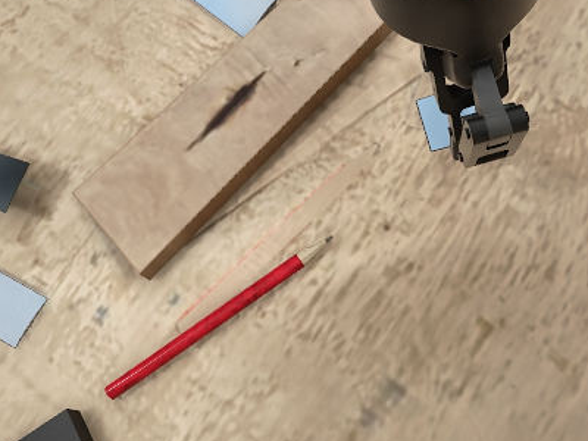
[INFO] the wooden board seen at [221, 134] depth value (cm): 46
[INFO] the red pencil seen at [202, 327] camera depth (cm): 43
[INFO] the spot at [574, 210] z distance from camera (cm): 42
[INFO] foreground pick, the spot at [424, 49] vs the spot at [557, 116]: spot at [424, 49]
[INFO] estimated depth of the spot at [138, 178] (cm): 46
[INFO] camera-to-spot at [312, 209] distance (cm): 45
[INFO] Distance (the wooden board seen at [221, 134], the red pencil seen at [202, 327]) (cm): 12
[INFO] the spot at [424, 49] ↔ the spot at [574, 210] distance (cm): 14
